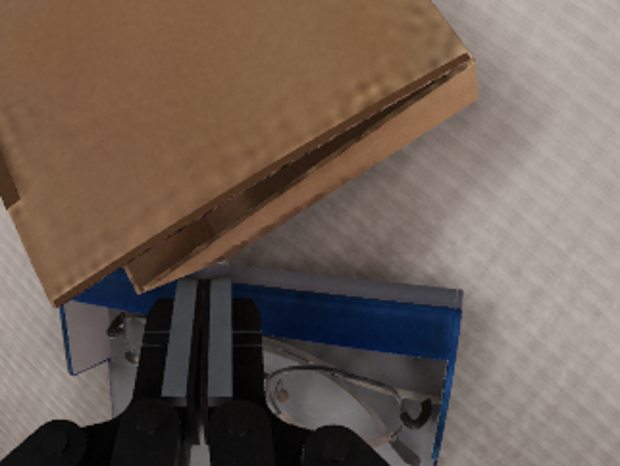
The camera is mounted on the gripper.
Could you estimate how far the eyeglasses seen at column 332, row 389 is from the camera?
a) 29.5 cm
b) 17.0 cm
Answer: b
In the actual world, the spot at pixel column 239, row 357 is how far from the brown cardboard box seen at column 133, row 29?
a) 26.1 cm
b) 8.1 cm
c) 17.7 cm
d) 12.0 cm
Answer: b
I need the actual distance from the spot at pixel column 424, row 445 to the eyeglasses seen at column 332, row 389, not the on-screen one.
a) 8.7 cm
b) 4.7 cm
c) 15.9 cm
Answer: b
Checking: how far is the spot at pixel column 309, row 366 from the spot at pixel column 285, row 104?
a) 9.3 cm
b) 18.8 cm
c) 4.6 cm
Answer: a
